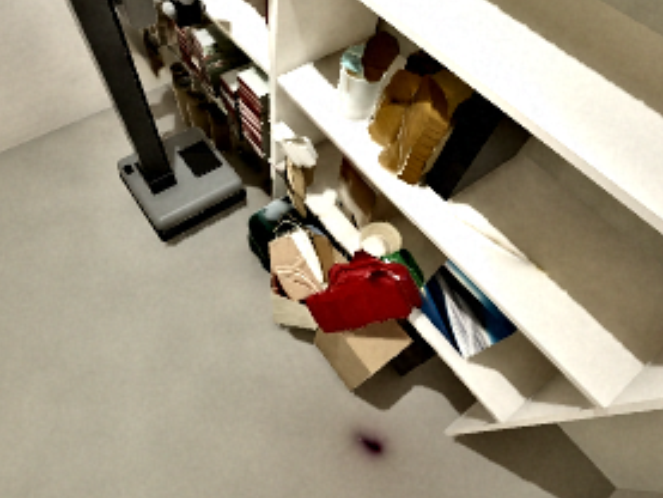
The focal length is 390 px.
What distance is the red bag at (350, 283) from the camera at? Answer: 1.24 metres
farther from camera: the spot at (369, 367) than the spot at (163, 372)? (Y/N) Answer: N
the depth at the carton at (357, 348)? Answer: 1.34 metres
